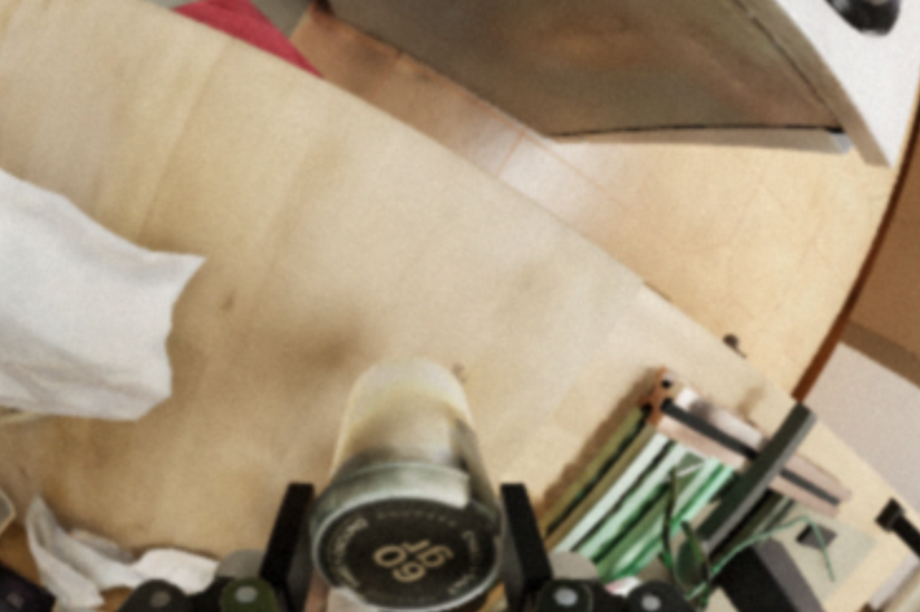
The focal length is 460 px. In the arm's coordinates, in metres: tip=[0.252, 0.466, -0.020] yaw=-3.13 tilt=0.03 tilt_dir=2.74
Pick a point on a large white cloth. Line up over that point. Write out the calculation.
Large white cloth: pixel (64, 338)
Going straight down, the gripper lands at: (404, 400)
Gap right in the picture ≈ -0.147 m
Gap up in the picture ≈ 0.034 m
Picture right, in the arm's axes = (cos(yaw), sin(yaw)) = (cos(-3.13), sin(-3.13)) = (-1.000, -0.012)
Picture up, in the arm's axes = (-sin(yaw), cos(yaw)) = (0.012, -1.000)
Move = gap right × picture right + gap up × picture up = -0.147 × (-1.000, -0.012) + 0.034 × (0.012, -1.000) = (0.147, -0.032) m
New position = tip + move = (0.252, 0.466) + (0.147, -0.032) = (0.399, 0.434) m
Distance to move = √(0.147² + (-0.032)²) = 0.150 m
Lined up to begin with (within 0.02 m)? 0.150 ≥ 0.02, so no
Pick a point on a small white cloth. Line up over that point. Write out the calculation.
Small white cloth: pixel (66, 578)
Going straight down, the gripper lands at: (404, 400)
Gap right in the picture ≈ -0.271 m
Gap up in the picture ≈ -0.188 m
Picture right, in the arm's axes = (cos(yaw), sin(yaw)) = (cos(-3.13), sin(-3.13)) = (-1.000, -0.012)
Picture up, in the arm's axes = (-sin(yaw), cos(yaw)) = (0.012, -1.000)
Move = gap right × picture right + gap up × picture up = -0.271 × (-1.000, -0.012) + (-0.188) × (0.012, -1.000) = (0.269, 0.191) m
New position = tip + move = (0.252, 0.466) + (0.269, 0.191) = (0.521, 0.657) m
Distance to move = √(0.269² + 0.191²) = 0.330 m
Lined up to begin with (within 0.02 m)? 0.330 ≥ 0.02, so no
